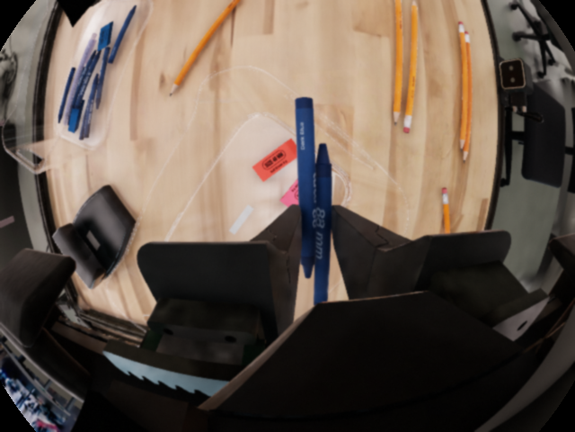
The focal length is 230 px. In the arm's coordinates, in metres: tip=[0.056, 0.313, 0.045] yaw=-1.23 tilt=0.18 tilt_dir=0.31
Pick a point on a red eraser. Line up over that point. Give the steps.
Red eraser: pixel (264, 169)
Spot straight below the gripper: (302, 179)
Offset right in the picture: about -0.037 m
Offset up in the picture: about 0.012 m
Picture right, in the arm's axes = (cos(yaw), sin(yaw)) = (cos(-1.23), sin(-1.23)) = (0.334, -0.942)
Picture up, in the arm's axes = (-sin(yaw), cos(yaw)) = (0.942, 0.334)
Move = offset right * picture right + offset up * picture up = -0.037 * (0.334, -0.942) + 0.012 * (0.942, 0.334) = (-0.001, 0.039) m
Goal = tip + move = (0.056, 0.313) + (-0.001, 0.039) = (0.055, 0.352) m
Distance to move = sqrt((-0.001)^2 + 0.039^2) = 0.039 m
Lined up to begin with (within 0.02 m)? 0.039 >= 0.02, so no
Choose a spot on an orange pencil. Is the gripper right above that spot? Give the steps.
Orange pencil: pixel (400, 70)
Spot straight below the gripper: (302, 179)
Offset right in the picture: about 0.111 m
Offset up in the picture: about 0.123 m
Picture right, in the arm's axes = (cos(yaw), sin(yaw)) = (cos(-1.23), sin(-1.23)) = (0.334, -0.942)
Picture up, in the arm's axes = (-sin(yaw), cos(yaw)) = (0.942, 0.334)
Move = offset right * picture right + offset up * picture up = 0.111 * (0.334, -0.942) + 0.123 * (0.942, 0.334) = (0.153, -0.063) m
Goal = tip + move = (0.056, 0.313) + (0.153, -0.063) = (0.209, 0.250) m
Distance to move = sqrt(0.153^2 + (-0.063)^2) = 0.165 m
Lined up (within 0.02 m)? 0.165 >= 0.02, so no
